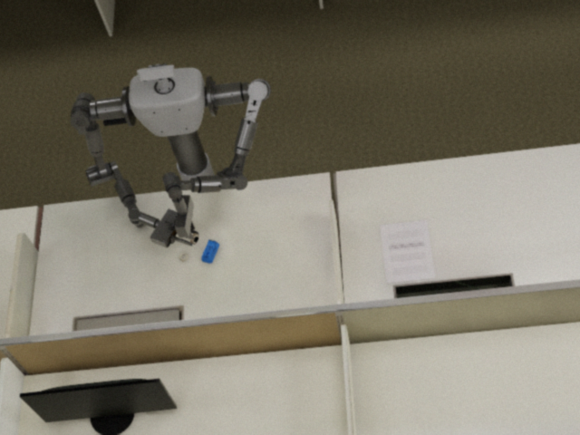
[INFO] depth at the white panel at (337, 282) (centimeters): 395
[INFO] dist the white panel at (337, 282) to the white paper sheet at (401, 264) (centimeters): 38
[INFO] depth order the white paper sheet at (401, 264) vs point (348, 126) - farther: point (348, 126)
